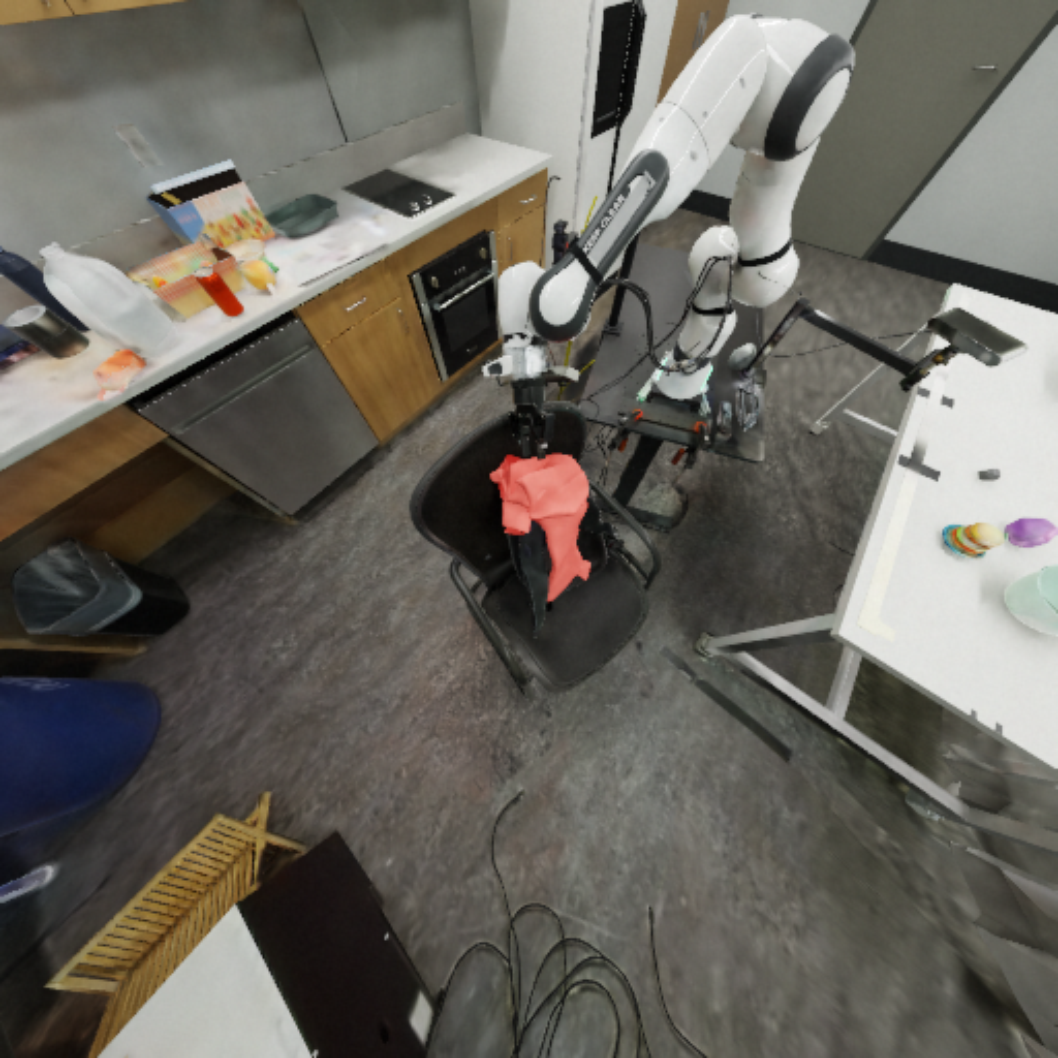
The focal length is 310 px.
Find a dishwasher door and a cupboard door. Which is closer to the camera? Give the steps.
Dishwasher door: at (259, 424), depth: about 126.0 cm
Cupboard door: at (383, 379), depth: about 161.6 cm
Compare the depths: 126.0 < 161.6
Closer to the camera: dishwasher door
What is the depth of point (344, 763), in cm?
124.4
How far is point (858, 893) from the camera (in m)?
1.084
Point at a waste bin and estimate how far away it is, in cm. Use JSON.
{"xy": [102, 581], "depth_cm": 118.5}
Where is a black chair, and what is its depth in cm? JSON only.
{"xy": [447, 515], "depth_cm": 77.5}
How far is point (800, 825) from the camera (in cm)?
116.2
